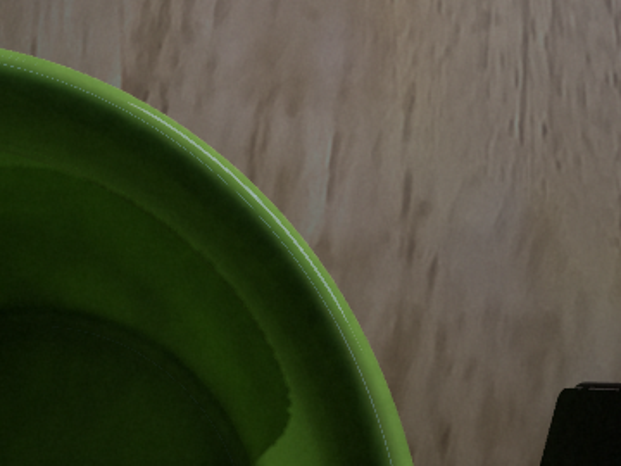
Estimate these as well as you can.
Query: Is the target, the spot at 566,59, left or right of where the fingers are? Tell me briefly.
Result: For the spot at 566,59, it's right.
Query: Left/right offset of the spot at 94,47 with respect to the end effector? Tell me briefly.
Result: Should be 19 millimetres left.
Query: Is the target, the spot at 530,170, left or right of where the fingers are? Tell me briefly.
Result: Right.
